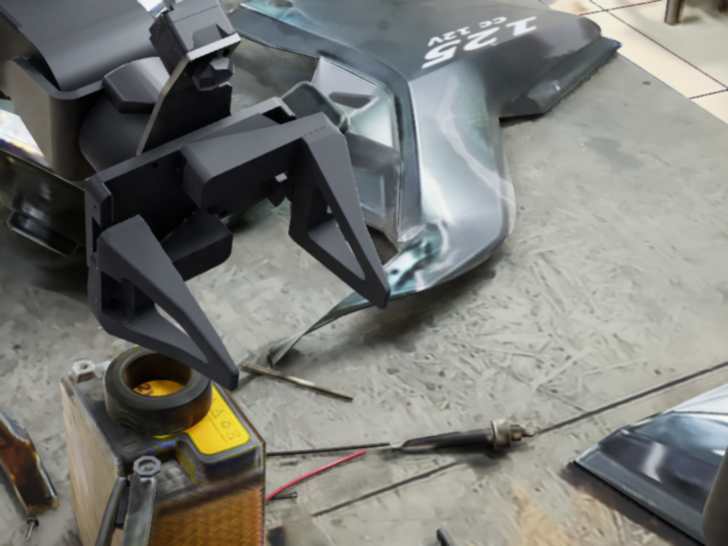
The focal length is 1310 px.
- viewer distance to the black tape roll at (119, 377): 66.8 cm.
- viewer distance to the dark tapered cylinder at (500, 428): 85.0 cm.
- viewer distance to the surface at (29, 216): 94.7 cm.
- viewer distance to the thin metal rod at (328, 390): 89.5 cm.
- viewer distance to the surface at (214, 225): 60.7 cm.
